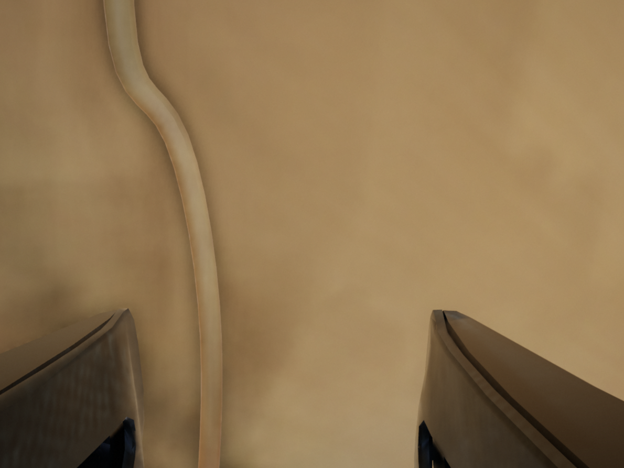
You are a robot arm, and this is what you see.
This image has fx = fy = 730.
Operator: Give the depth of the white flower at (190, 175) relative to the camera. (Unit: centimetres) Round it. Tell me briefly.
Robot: About 9 cm from the camera.
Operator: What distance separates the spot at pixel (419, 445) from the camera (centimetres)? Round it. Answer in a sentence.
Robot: The spot at pixel (419, 445) sits about 7 cm away.
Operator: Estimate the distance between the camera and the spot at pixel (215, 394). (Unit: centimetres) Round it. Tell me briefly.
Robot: Estimated at 9 cm.
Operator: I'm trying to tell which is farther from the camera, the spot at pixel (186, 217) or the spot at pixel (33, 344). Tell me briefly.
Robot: Farther: the spot at pixel (186, 217)
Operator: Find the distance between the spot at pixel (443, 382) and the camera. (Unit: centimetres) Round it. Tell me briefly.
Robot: Roughly 6 cm from the viewpoint.
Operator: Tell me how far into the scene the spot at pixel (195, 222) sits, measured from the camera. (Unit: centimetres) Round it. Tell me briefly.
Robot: Roughly 9 cm.
